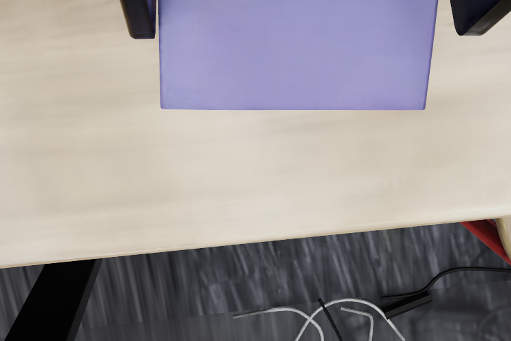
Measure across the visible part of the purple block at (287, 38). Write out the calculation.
Physical size ≈ 7.4 cm
Endpoints: (159, 38), (433, 38)
Size in the image = 433 - 159 = 274 px
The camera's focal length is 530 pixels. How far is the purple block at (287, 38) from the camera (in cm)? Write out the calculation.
Distance = focal length * physical size / size in the image = 530 * 7.4 / 274 = 14.3 cm
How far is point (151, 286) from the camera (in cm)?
137.7
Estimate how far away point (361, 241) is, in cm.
133.9
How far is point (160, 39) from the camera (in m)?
0.145
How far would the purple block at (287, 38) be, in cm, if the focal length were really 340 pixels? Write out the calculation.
Distance = focal length * physical size / size in the image = 340 * 7.4 / 274 = 9.2 cm
